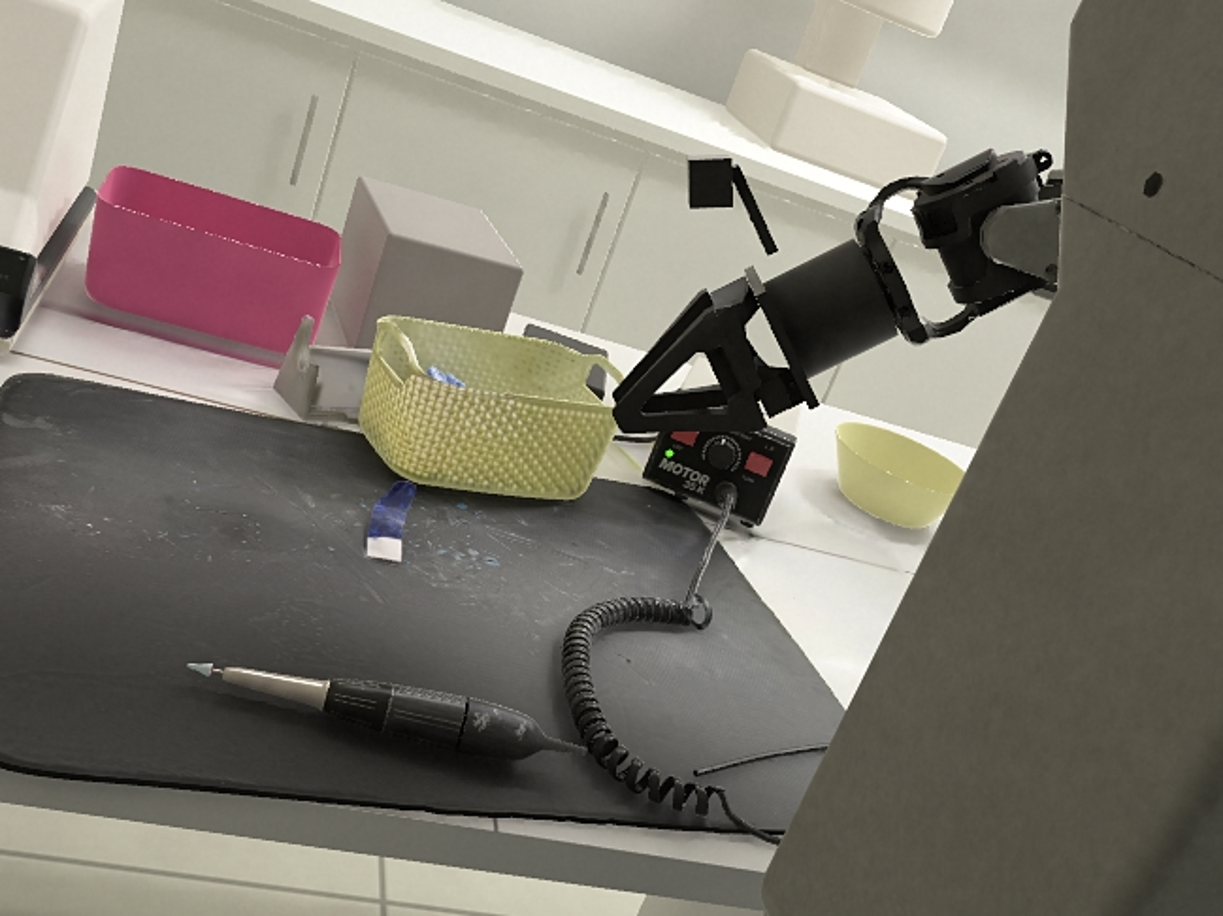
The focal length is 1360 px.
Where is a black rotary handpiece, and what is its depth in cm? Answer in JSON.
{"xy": [366, 707], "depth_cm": 65.1}
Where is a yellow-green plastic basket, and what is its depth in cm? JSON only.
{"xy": [436, 426], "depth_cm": 90.1}
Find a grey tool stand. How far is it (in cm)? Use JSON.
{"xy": [345, 376], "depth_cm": 99.6}
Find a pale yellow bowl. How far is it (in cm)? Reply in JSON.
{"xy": [875, 481], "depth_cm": 120.3}
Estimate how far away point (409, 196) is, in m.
1.175
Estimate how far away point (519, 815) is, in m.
0.652
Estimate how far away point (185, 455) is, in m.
0.845
